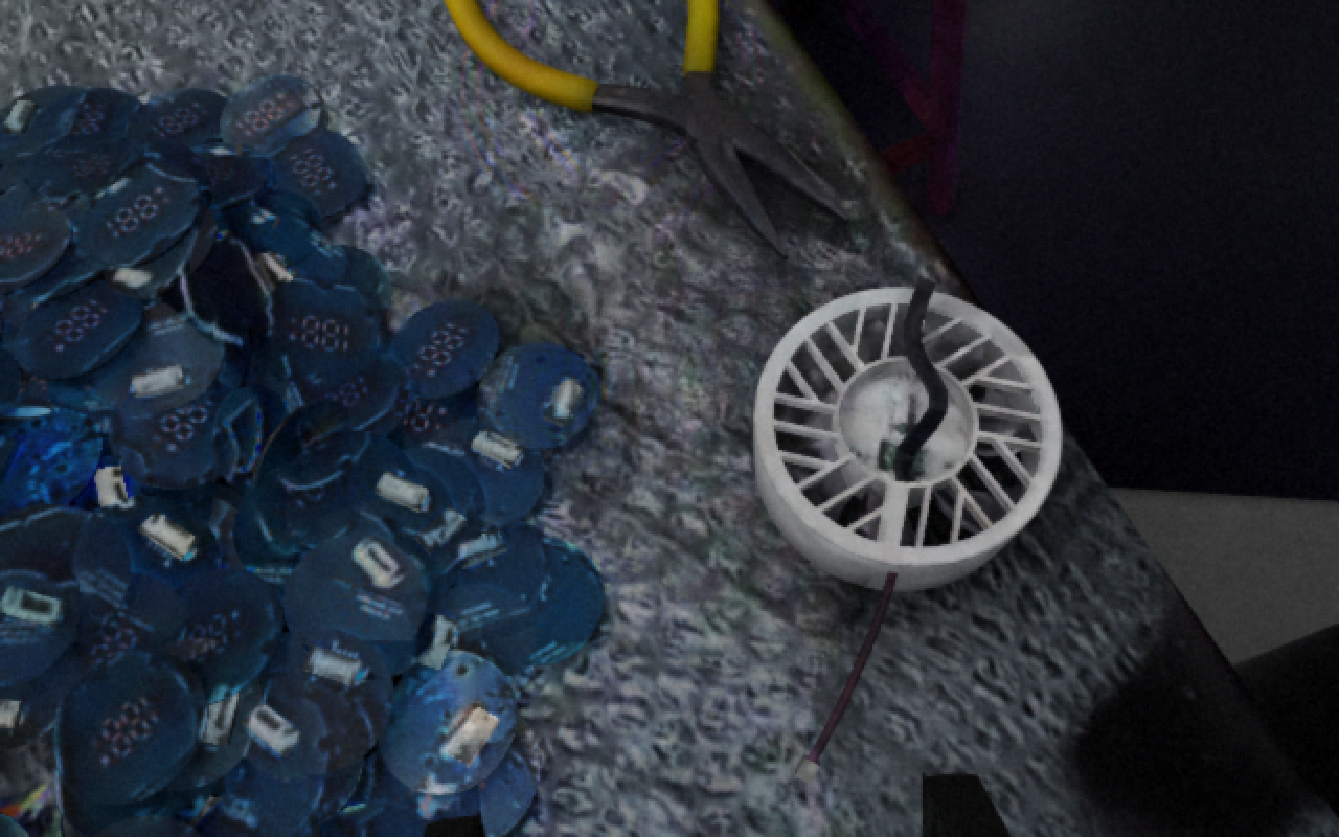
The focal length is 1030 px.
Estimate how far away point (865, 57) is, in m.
1.285
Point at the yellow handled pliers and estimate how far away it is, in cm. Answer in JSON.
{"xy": [722, 122], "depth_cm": 31.7}
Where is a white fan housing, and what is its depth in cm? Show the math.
Location: (842, 388)
Edges: (753, 427), (942, 585)
Size in pixels = sqrt((942 - 753)**2 + (585 - 427)**2) = 246 px
True size ~ 6.1 cm
Depth = focal length * true size / size in pixels = 1030 * 6.1 / 246 = 25.5 cm
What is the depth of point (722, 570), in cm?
27.0
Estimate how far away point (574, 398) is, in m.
0.286
